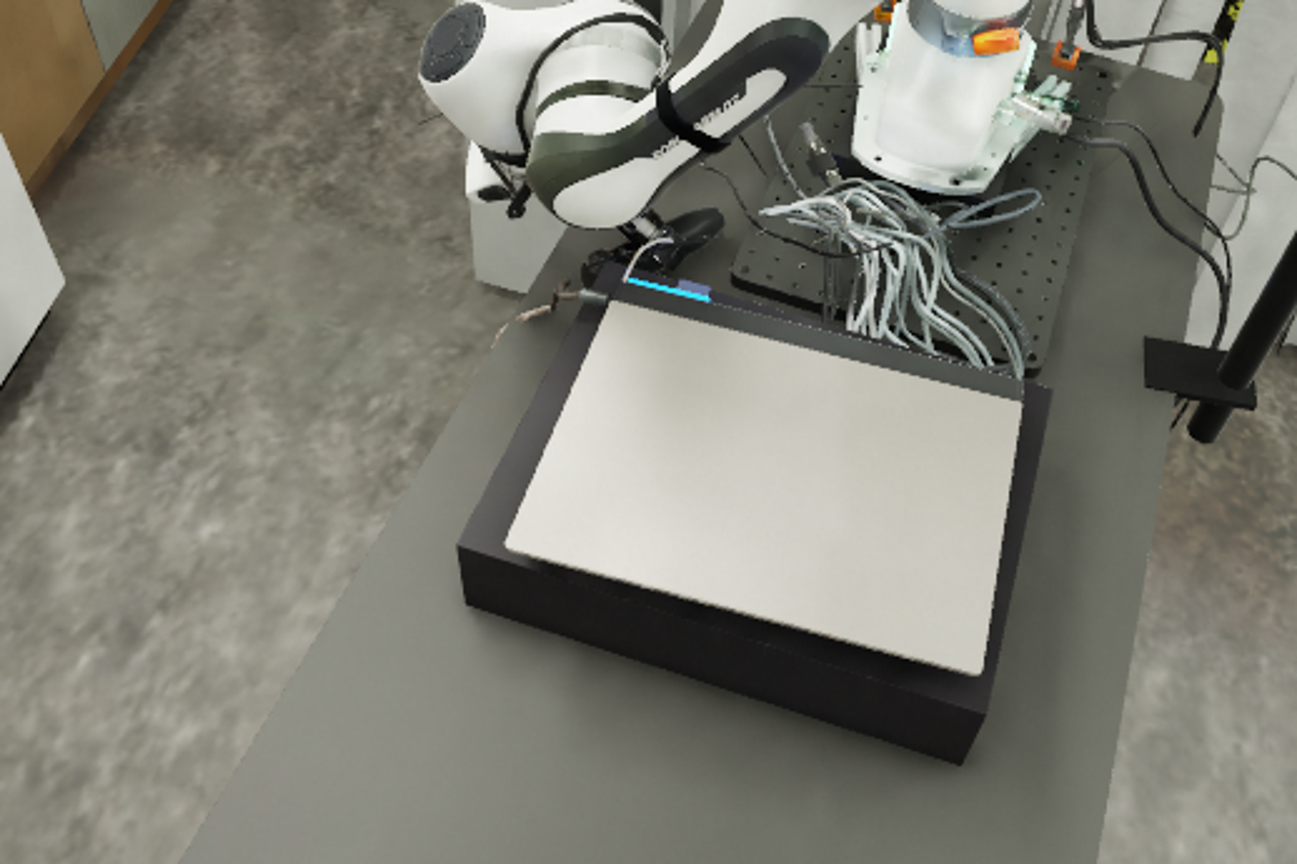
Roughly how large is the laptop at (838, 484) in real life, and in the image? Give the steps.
Real size ≈ 33.9 cm
Edges: (563, 411), (1003, 529)
Size in pixels = √((1003 − 563)² + (529 − 411)²) = 456 px
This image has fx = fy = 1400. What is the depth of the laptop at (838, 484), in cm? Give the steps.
Depth = focal length × real size / size in pixels = 1400 × 33.9 / 456 = 104.1 cm
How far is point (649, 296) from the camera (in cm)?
114.6
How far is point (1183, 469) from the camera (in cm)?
229.8
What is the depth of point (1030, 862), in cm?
100.4
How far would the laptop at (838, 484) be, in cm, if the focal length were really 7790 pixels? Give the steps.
Depth = focal length × real size / size in pixels = 7790 × 33.9 / 456 = 579.1 cm
